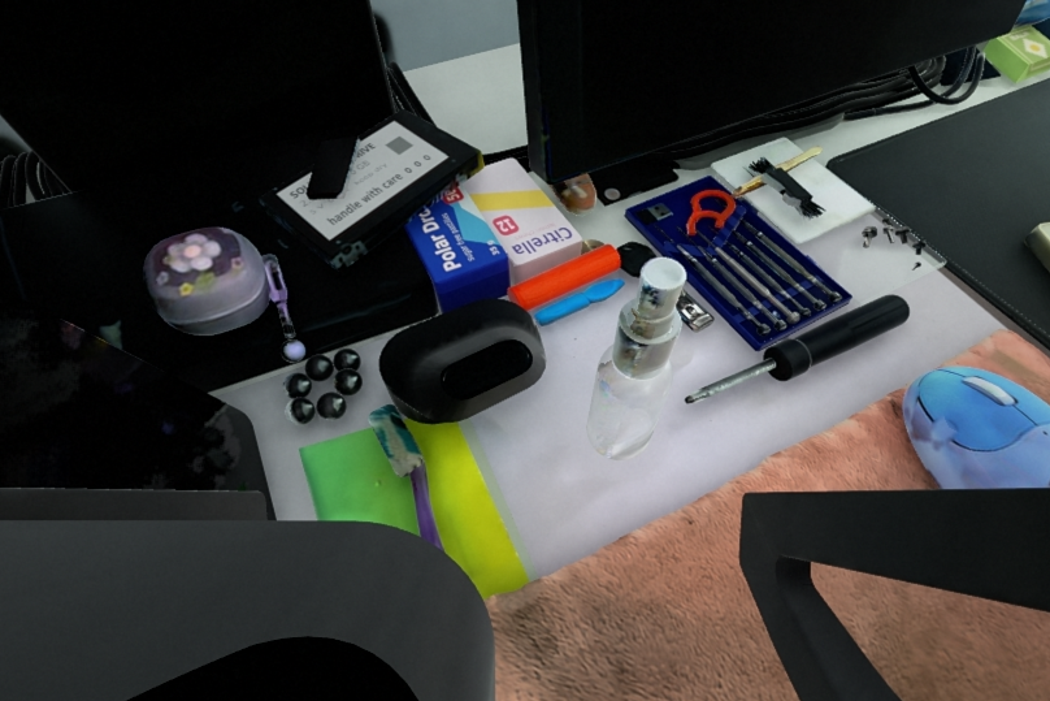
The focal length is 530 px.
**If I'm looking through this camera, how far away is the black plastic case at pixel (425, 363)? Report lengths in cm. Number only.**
23.6

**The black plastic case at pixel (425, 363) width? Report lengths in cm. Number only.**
7.5

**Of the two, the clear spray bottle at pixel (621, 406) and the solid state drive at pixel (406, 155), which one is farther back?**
solid state drive

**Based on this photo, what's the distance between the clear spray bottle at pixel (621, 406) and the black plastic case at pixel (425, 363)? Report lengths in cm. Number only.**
8.9

